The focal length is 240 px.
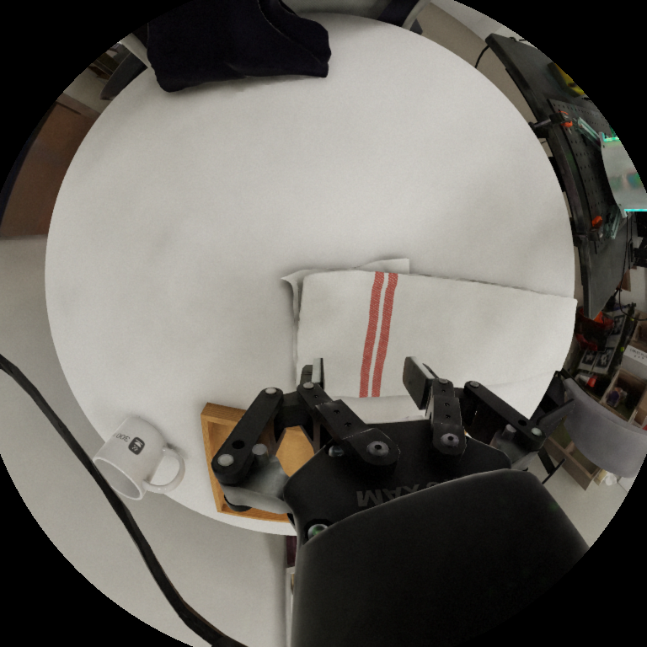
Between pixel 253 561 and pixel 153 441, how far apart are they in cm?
63.1

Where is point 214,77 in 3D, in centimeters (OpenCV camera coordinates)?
(-11.4, -25.6, 13.6)

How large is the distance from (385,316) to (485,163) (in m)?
0.24

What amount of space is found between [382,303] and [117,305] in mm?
307

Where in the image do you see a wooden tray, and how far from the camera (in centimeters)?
(224, 418), 23.8 centimeters

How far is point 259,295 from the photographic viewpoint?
8.97 inches

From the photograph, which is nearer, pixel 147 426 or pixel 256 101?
pixel 256 101

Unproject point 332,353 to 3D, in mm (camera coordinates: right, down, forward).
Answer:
(9, 31, 247)

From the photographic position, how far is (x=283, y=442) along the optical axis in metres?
0.27

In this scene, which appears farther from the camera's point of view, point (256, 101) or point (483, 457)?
point (256, 101)

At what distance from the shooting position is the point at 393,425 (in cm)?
9.0

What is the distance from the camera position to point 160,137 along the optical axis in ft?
0.55

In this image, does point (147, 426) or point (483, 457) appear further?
point (147, 426)

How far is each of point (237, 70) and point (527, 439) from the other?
35.0 cm

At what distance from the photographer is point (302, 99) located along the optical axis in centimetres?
17.2

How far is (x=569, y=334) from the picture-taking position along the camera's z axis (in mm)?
264

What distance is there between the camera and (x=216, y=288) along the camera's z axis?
8.73 inches

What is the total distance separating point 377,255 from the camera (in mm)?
226

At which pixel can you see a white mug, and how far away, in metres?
(131,460), 0.192 metres
